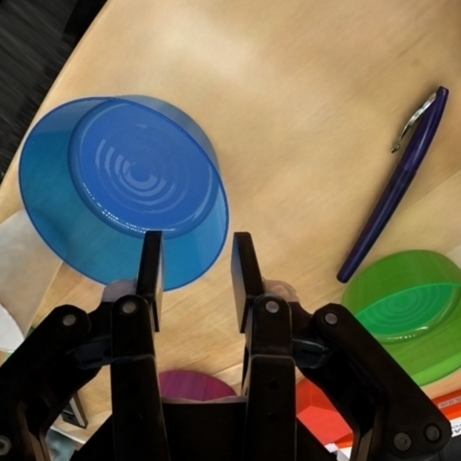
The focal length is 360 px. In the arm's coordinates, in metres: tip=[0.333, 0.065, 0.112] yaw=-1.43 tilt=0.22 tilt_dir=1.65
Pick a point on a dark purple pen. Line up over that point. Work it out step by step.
Dark purple pen: at (371, 230)
Where the gripper would land: (220, 175)
Gap right in the image ≈ 0.094 m
Gap up in the image ≈ -0.021 m
Image right, in the arm's axes = (cos(yaw), sin(yaw)) = (cos(-1.43), sin(-1.43)) = (0.140, -0.990)
Image up, in the arm's axes = (-sin(yaw), cos(yaw)) = (0.990, 0.140)
Move = gap right × image right + gap up × image up = 0.094 × (0.140, -0.990) + (-0.021) × (0.990, 0.140) = (-0.008, -0.096) m
Target = tip + move = (0.333, 0.065) + (-0.008, -0.096) = (0.325, -0.031) m
Length of the move = √((-0.008)² + (-0.096)²) = 0.096 m
Lined up to begin with (within 0.02 m)? 0.096 ≥ 0.02, so no
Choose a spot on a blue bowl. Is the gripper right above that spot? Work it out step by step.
Blue bowl: at (100, 213)
Where the gripper would land: (220, 175)
Gap right in the image ≈ -0.081 m
Gap up in the image ≈ -0.039 m
Image right, in the arm's axes = (cos(yaw), sin(yaw)) = (cos(-1.43), sin(-1.43)) = (0.140, -0.990)
Image up, in the arm's axes = (-sin(yaw), cos(yaw)) = (0.990, 0.140)
Move = gap right × image right + gap up × image up = -0.081 × (0.140, -0.990) + (-0.039) × (0.990, 0.140) = (-0.050, 0.075) m
Target = tip + move = (0.333, 0.065) + (-0.050, 0.075) = (0.283, 0.140) m
Length of the move = √((-0.050)² + 0.075²) = 0.090 m
Lined up (within 0.02 m)? 0.090 ≥ 0.02, so no
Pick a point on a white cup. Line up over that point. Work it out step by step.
White cup: at (21, 280)
Where the gripper would land: (220, 175)
Gap right in the image ≈ -0.117 m
Gap up in the image ≈ -0.059 m
Image right, in the arm's axes = (cos(yaw), sin(yaw)) = (cos(-1.43), sin(-1.43)) = (0.140, -0.990)
Image up, in the arm's axes = (-sin(yaw), cos(yaw)) = (0.990, 0.140)
Move = gap right × image right + gap up × image up = -0.117 × (0.140, -0.990) + (-0.059) × (0.990, 0.140) = (-0.075, 0.108) m
Target = tip + move = (0.333, 0.065) + (-0.075, 0.108) = (0.258, 0.173) m
Length of the move = √((-0.075)² + 0.108²) = 0.131 m
Lined up to begin with (within 0.02 m)? 0.131 ≥ 0.02, so no
